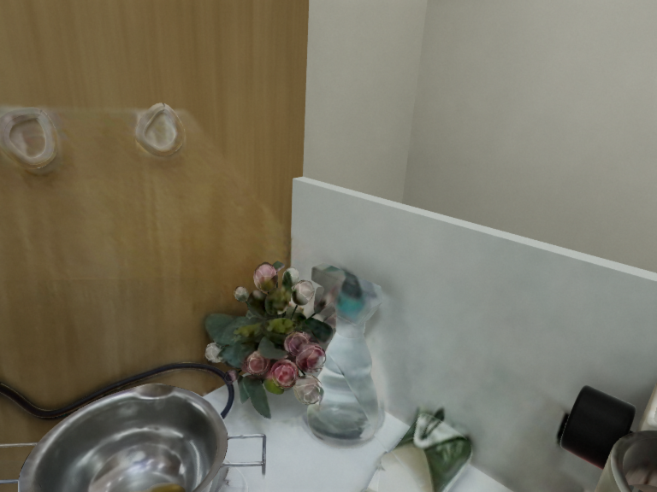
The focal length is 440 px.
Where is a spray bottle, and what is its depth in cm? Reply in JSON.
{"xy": [352, 383], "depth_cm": 44.6}
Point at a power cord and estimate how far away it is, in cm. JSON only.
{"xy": [6, 391], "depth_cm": 35.0}
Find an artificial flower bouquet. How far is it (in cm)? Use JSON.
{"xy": [281, 336], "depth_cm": 47.8}
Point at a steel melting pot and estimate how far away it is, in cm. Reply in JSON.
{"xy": [158, 424], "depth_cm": 36.1}
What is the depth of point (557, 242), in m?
1.119
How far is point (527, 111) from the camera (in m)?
1.090
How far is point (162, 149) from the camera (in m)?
0.390
